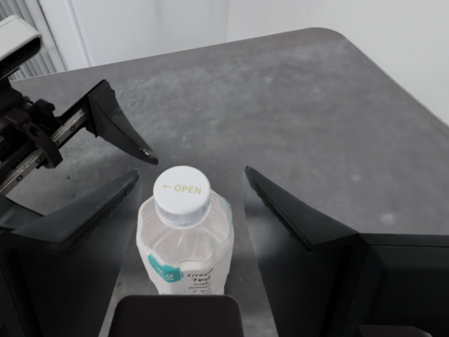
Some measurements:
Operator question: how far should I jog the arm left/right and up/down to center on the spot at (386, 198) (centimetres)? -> right: 24.6 cm, down: 16.1 cm
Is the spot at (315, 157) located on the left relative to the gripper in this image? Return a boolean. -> false
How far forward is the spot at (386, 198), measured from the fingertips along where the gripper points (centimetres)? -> around 21.6 cm
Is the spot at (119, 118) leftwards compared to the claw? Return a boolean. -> true
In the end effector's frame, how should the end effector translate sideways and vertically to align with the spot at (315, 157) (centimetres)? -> right: 17.1 cm, down: 13.4 cm
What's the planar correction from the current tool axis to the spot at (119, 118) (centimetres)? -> left: 6.6 cm, down: 2.7 cm
